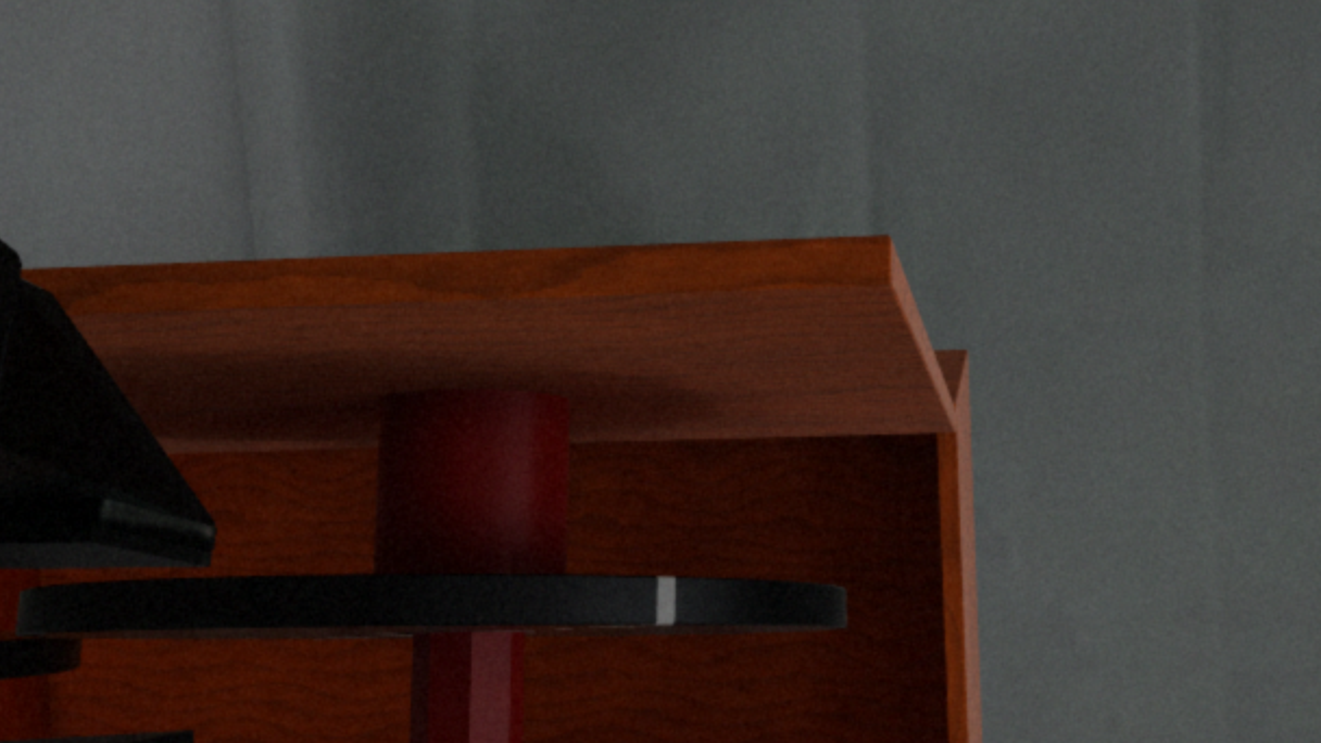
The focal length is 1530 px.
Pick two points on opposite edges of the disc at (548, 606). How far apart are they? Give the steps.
Physical span ~ 12.5 cm
Edge pixels: (17, 606), (844, 606)
Span in pixels = 844 - 17 = 827 px
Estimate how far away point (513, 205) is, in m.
1.107
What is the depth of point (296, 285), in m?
0.186
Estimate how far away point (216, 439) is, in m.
0.347
